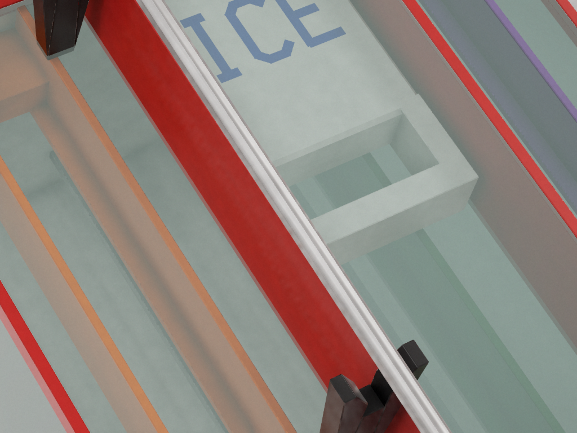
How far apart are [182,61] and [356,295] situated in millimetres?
83

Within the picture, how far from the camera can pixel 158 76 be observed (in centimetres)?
65.2

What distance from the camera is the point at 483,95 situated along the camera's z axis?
0.649m

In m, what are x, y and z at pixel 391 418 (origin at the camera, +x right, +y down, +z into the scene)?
(0.029, 0.057, 0.584)

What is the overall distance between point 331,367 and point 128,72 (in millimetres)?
125

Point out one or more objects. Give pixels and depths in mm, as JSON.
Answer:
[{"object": "long rod", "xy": [390, 367], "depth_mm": 509}]

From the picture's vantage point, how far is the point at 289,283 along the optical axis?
62.4 cm

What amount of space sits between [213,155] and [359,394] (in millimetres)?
112

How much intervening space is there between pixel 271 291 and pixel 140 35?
9.2 cm

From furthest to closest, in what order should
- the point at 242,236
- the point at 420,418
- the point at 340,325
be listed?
the point at 242,236, the point at 340,325, the point at 420,418

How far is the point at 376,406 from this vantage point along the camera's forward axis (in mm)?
571

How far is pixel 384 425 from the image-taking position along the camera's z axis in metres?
0.586

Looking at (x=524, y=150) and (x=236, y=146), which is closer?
(x=236, y=146)

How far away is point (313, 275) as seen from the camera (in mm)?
606

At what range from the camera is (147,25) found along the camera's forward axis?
0.644 m

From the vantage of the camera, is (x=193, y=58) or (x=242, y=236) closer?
(x=193, y=58)

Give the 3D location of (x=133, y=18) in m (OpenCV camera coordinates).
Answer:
(-0.049, -0.063, 0.652)

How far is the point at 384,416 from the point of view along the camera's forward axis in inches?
22.78
